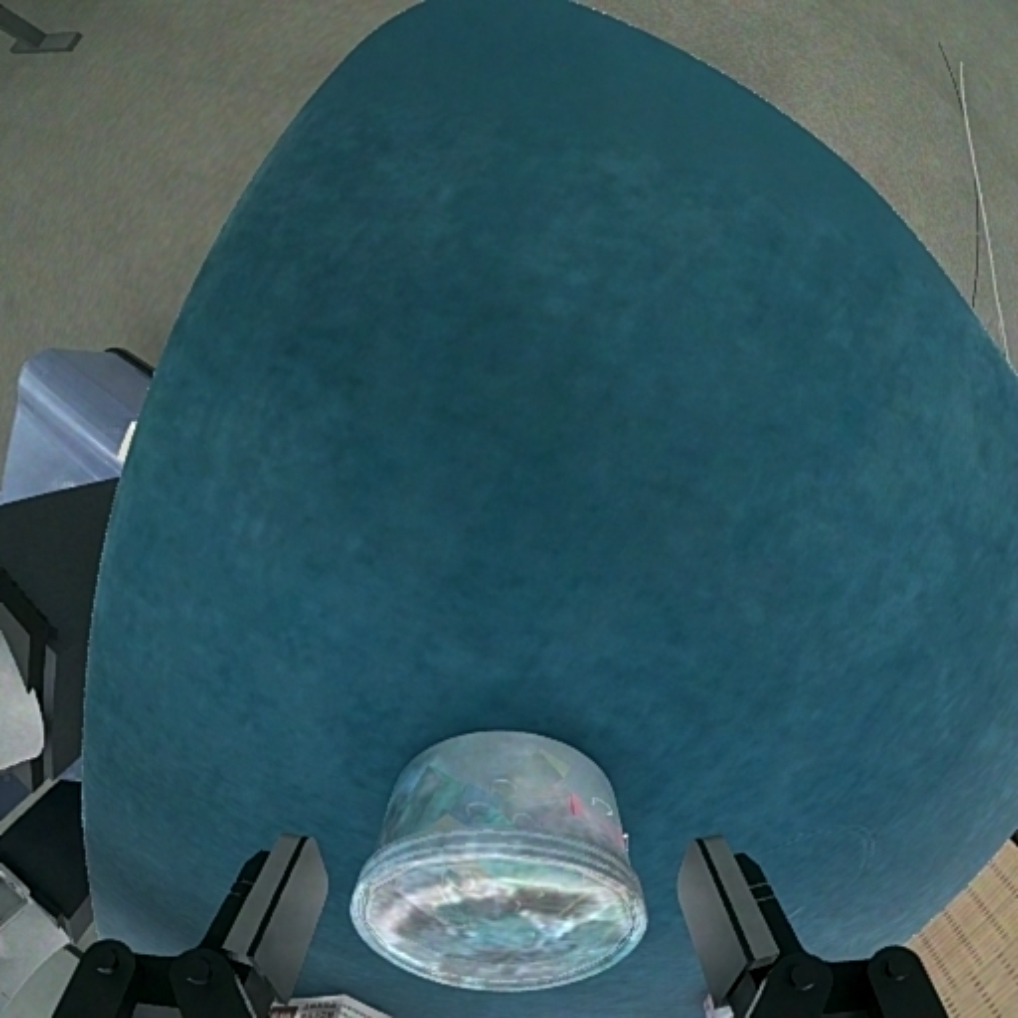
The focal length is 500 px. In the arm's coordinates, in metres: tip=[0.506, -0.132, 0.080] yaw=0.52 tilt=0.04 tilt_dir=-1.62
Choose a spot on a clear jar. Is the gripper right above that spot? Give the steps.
Clear jar: pixel (509, 794)
Spot straight below the gripper: (508, 687)
Offset right in the picture ≈ 0.001 m
Offset up in the picture ≈ -0.018 m
Picture right, in the arm's axes = (cos(yaw), sin(yaw)) = (cos(0.52), sin(0.52)) = (0.868, 0.497)
Picture up, in the arm's axes = (-sin(yaw), cos(yaw)) = (-0.497, 0.868)
Move = offset right × picture right + offset up × picture up = 0.001 × (0.868, 0.497) + (-0.018) × (-0.497, 0.868) = (0.010, -0.015) m
Target = tip + move = (0.506, -0.132) + (0.010, -0.015) = (0.516, -0.147) m
Length of the move = √(0.010² + (-0.015)²) = 0.018 m
Lined up (within 0.02 m)? 0.018 < 0.02, so yes
